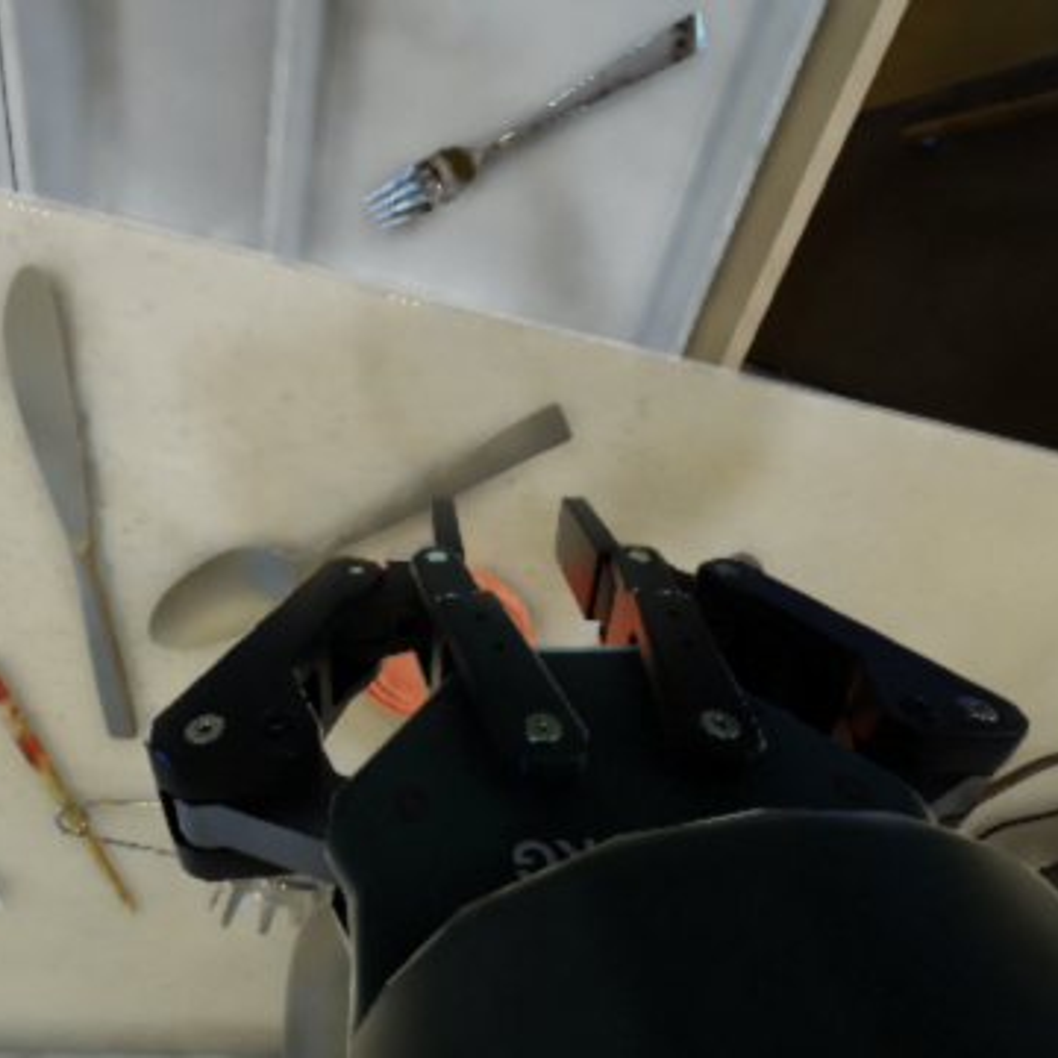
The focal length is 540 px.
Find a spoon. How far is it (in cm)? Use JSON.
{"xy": [260, 577], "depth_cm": 25.0}
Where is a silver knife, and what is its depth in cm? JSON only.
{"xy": [24, 295], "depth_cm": 18.7}
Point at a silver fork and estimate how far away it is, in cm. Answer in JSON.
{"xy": [459, 166], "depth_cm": 31.1}
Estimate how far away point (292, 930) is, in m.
0.388
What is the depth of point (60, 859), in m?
0.335
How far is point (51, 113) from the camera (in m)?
0.272
